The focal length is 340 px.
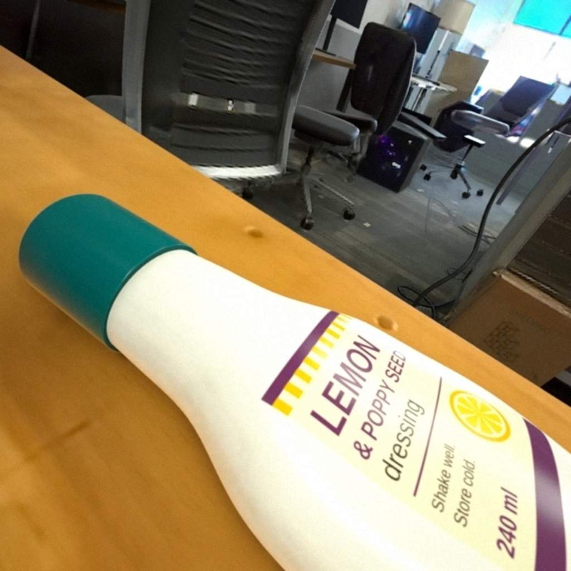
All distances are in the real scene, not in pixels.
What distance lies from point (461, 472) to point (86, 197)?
113 mm

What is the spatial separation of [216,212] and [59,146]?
10.0 cm

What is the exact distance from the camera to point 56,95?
0.830 ft

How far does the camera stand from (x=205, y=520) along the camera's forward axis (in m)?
0.07

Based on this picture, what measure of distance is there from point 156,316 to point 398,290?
160.3 centimetres

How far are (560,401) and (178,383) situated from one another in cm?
15.7

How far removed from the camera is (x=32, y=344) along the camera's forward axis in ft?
0.32

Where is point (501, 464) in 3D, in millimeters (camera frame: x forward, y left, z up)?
(65, -41, -34)

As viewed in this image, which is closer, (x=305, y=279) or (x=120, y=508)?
(x=120, y=508)

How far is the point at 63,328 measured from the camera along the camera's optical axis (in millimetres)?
103

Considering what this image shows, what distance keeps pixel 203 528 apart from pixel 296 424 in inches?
1.45

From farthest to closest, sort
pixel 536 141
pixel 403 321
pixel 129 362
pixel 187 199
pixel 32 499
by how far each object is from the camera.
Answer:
pixel 536 141
pixel 187 199
pixel 403 321
pixel 129 362
pixel 32 499

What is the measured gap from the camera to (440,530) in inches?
2.16

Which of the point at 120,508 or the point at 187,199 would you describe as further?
the point at 187,199

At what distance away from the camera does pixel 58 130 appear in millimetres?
208

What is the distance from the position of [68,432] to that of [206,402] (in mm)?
40

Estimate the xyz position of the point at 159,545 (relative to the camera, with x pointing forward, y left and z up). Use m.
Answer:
(0.070, 0.026, -0.054)

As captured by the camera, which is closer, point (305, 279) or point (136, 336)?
point (136, 336)

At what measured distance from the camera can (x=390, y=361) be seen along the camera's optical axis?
3.14 inches

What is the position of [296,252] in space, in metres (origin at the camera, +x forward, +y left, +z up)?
(0.175, -0.006, 0.017)

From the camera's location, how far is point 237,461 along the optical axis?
6.2 cm

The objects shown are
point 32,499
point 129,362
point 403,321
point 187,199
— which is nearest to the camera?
point 32,499

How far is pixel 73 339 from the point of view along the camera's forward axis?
0.10 metres
